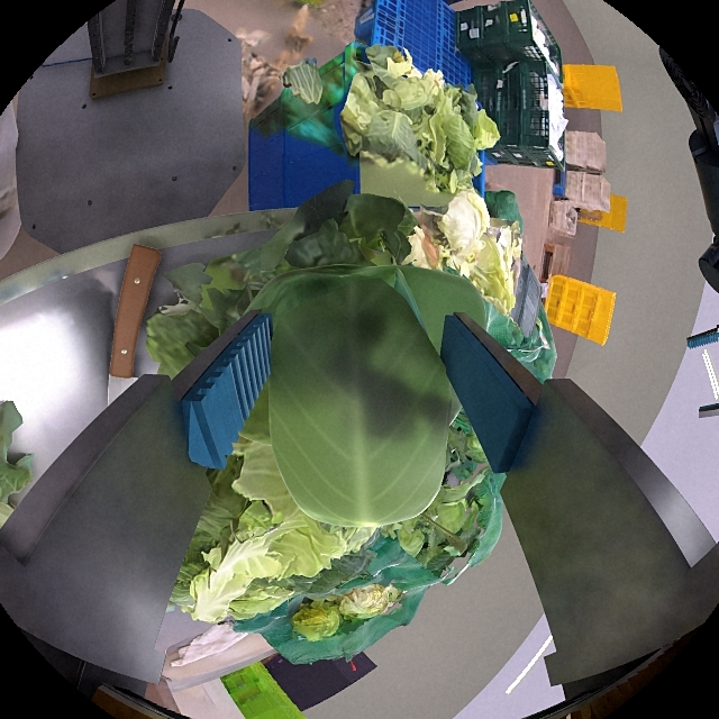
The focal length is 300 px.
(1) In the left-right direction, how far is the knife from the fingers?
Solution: From here, 17.9 cm to the left.
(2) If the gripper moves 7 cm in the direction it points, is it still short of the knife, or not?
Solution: Yes
